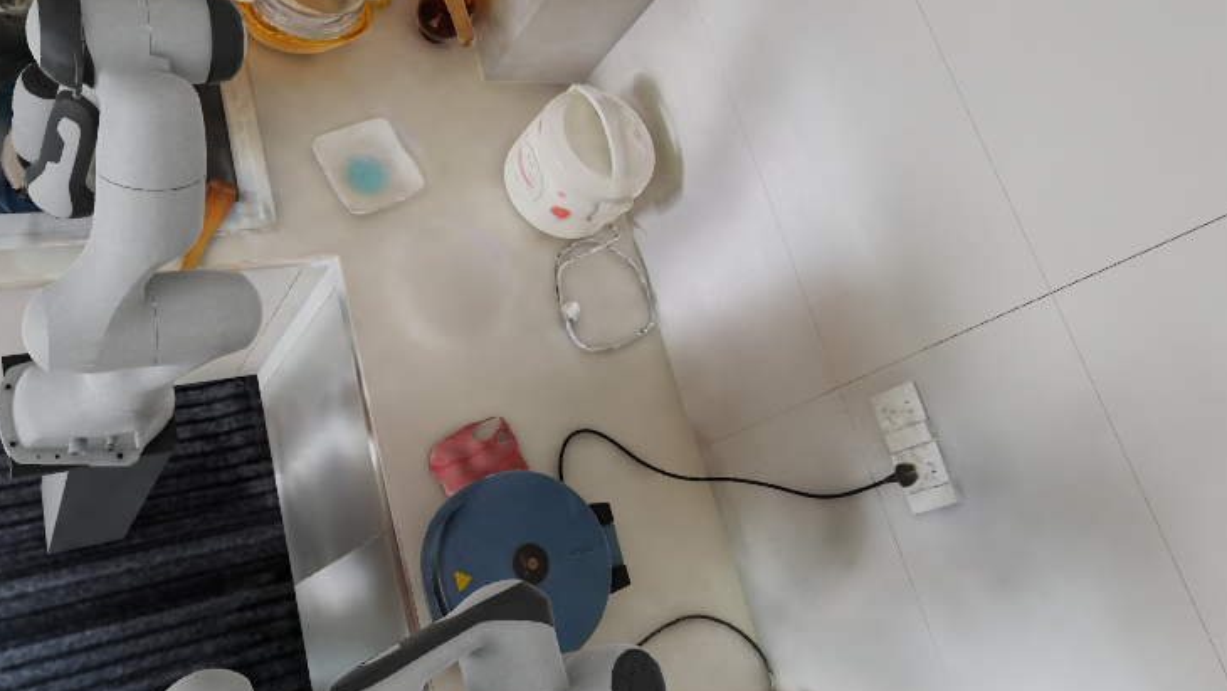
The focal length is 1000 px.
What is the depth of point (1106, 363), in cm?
118.6
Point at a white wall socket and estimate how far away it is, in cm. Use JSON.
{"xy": [933, 463], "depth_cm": 139.8}
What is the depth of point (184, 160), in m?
1.047
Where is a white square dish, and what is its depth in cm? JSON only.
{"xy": [387, 165], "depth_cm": 180.4}
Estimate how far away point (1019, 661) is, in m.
1.312
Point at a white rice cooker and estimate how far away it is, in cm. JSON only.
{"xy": [568, 150], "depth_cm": 173.9}
